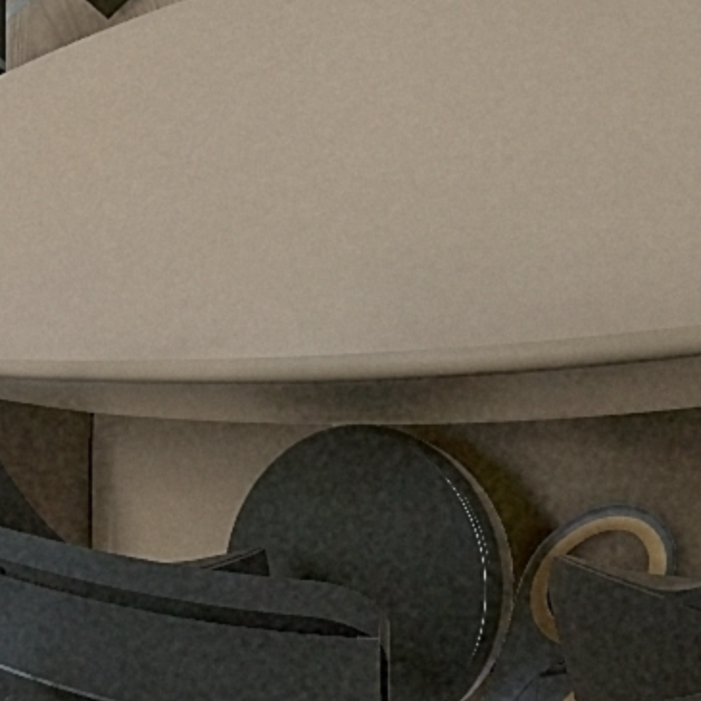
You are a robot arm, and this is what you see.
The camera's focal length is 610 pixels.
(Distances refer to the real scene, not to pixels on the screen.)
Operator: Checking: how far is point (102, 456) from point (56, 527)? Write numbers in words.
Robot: Thirty-nine millimetres
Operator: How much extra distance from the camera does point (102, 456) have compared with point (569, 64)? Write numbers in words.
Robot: One hundred seventy-five millimetres
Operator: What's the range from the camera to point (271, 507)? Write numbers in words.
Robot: One hundred seventy-six millimetres
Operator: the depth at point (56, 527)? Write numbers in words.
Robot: Two hundred thirty-seven millimetres
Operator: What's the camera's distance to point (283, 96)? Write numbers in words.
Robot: One hundred three millimetres
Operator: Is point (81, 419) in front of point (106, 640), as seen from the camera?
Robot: No
